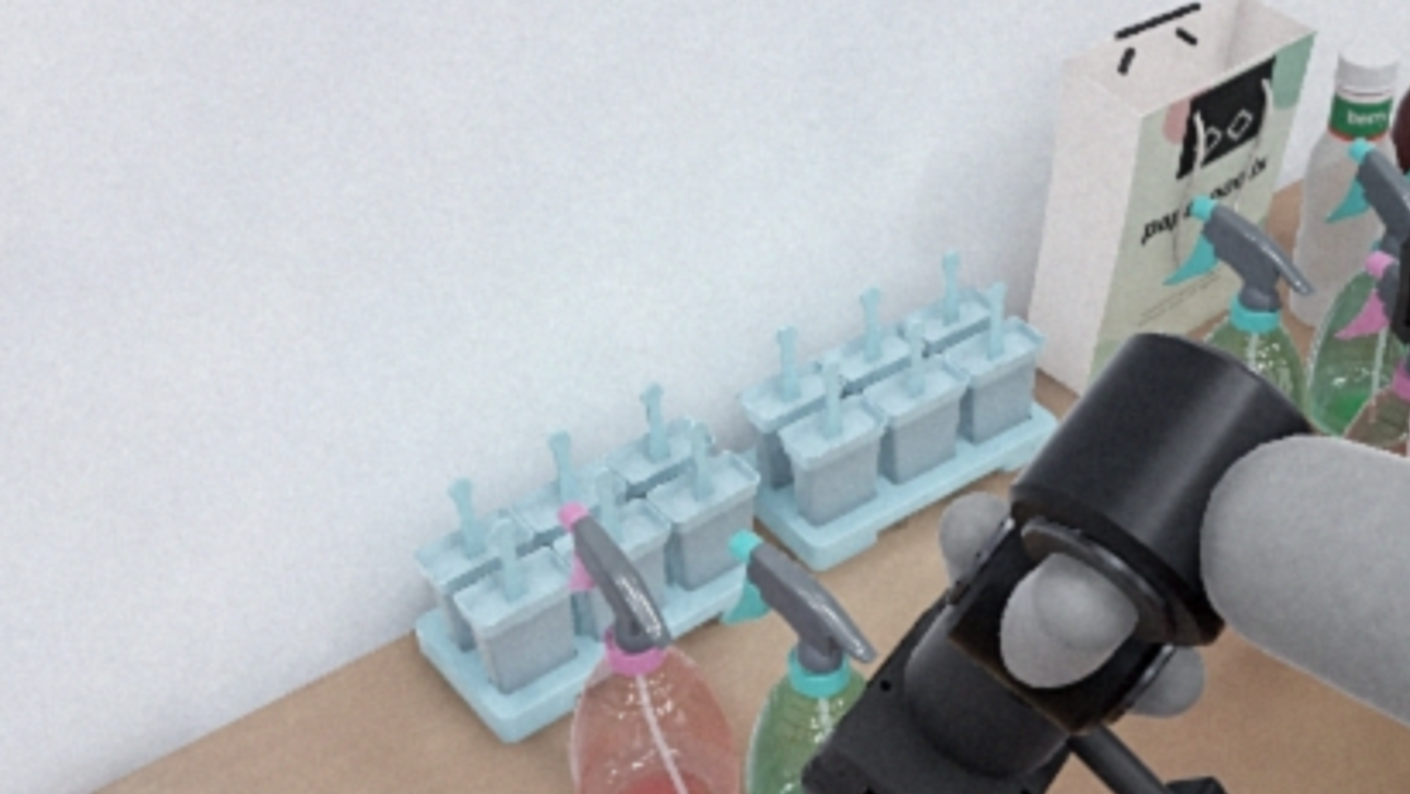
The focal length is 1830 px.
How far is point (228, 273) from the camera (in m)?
0.926
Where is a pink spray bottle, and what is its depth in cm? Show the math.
Pixel: (631, 785)
Edges: (570, 768), (735, 742)
Apparent size = √((735 - 570)² + (768 - 742)²) = 167 px
Real size ≈ 8.6 cm
Depth = focal length × real size / apparent size = 1830 × 8.6 / 167 = 94.2 cm
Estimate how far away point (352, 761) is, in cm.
103.5
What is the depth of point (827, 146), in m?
1.148
